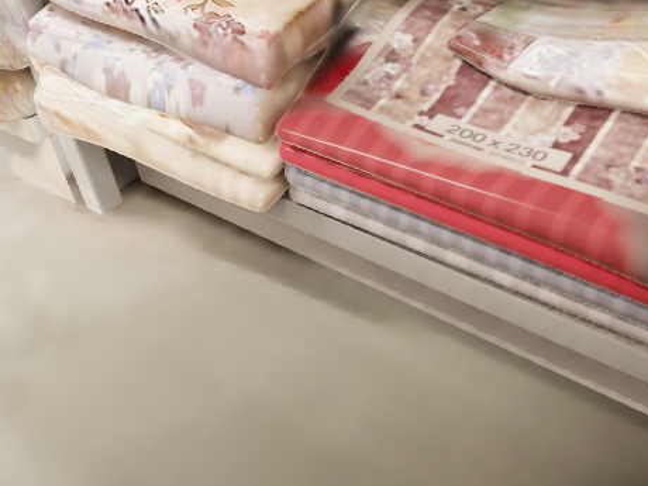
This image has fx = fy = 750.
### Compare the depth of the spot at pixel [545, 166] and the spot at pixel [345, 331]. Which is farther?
spot at pixel [345, 331]

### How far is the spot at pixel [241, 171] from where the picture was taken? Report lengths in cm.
63.0

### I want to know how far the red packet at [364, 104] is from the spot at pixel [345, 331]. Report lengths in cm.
22.2

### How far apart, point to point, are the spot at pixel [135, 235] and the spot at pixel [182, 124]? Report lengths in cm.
23.5

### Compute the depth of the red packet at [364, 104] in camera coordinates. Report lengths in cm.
57.6

